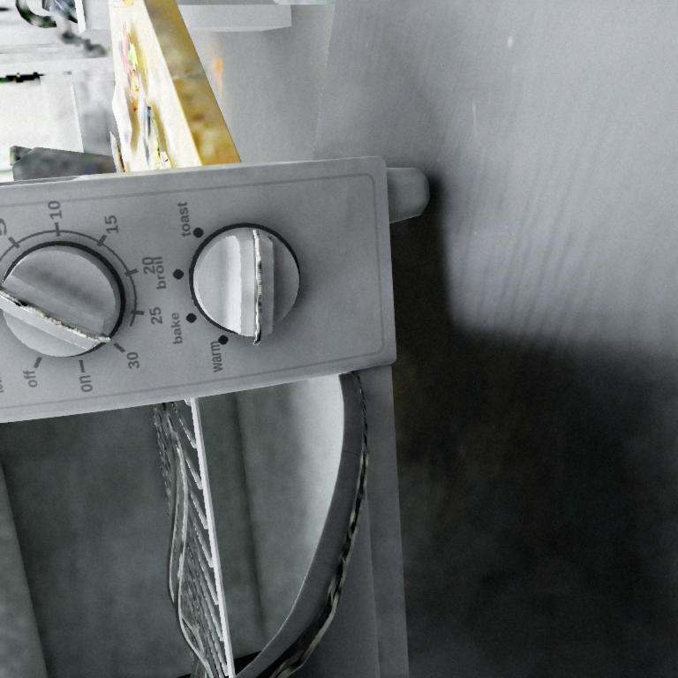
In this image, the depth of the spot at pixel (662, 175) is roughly 165 mm.
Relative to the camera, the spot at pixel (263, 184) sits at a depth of 230 mm.
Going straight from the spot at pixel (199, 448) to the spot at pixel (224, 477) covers 225 mm.
